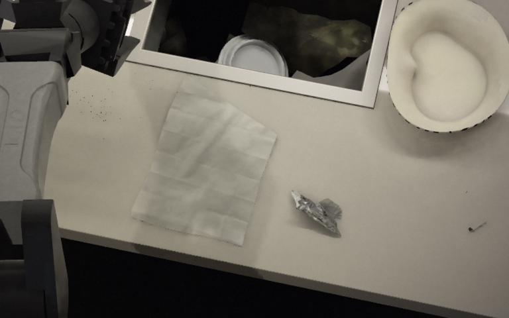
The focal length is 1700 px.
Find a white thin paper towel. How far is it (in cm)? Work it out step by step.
Location: (191, 155)
Edge pixels: (185, 233), (233, 106)
Apparent size = √((233 - 185)² + (233 - 106)²) = 136 px
Physical size ≈ 15.6 cm
Depth = focal length · physical size / apparent size = 1700 · 15.6 / 136 = 195.0 cm
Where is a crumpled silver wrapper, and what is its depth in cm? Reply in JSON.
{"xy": [334, 211], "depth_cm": 184.3}
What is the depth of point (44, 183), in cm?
153.5
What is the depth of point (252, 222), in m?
1.85
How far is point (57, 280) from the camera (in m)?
1.47
